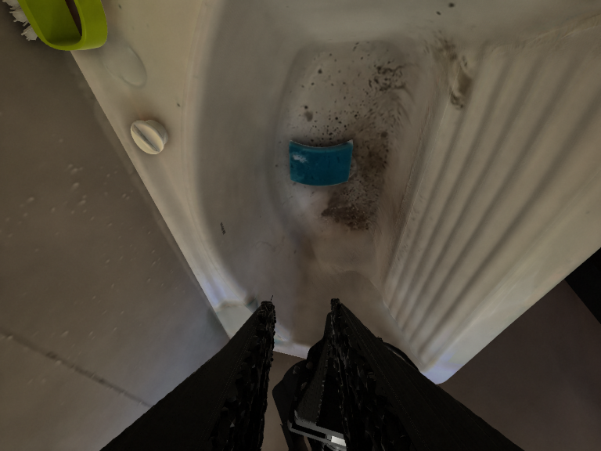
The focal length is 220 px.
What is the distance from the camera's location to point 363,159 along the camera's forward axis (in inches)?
16.27

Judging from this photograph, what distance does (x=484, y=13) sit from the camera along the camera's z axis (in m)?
0.154

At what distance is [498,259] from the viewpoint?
195 mm

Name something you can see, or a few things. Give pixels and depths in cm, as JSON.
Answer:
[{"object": "white sink plug", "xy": [150, 130], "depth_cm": 17.5}, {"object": "green scrubbing brush", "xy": [42, 18], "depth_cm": 12.7}, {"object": "blue sponge", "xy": [329, 167], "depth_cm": 41.0}]

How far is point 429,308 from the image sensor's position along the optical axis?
292mm

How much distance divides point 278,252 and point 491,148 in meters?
0.350

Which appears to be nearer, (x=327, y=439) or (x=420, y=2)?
(x=420, y=2)

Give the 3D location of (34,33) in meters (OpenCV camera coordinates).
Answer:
(-0.157, -0.113, 0.131)

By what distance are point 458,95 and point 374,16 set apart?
0.105 meters

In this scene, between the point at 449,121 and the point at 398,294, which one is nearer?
the point at 449,121

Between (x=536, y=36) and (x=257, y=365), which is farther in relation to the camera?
(x=536, y=36)

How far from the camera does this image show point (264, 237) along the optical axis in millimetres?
410

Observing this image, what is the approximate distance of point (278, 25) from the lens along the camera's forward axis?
20.8 cm

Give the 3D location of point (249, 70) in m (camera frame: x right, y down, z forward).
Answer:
(-0.050, -0.152, 0.219)

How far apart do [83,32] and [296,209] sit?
0.398 metres

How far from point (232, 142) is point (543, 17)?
0.868 ft

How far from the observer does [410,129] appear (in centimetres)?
28.4

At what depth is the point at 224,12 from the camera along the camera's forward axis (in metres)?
0.143
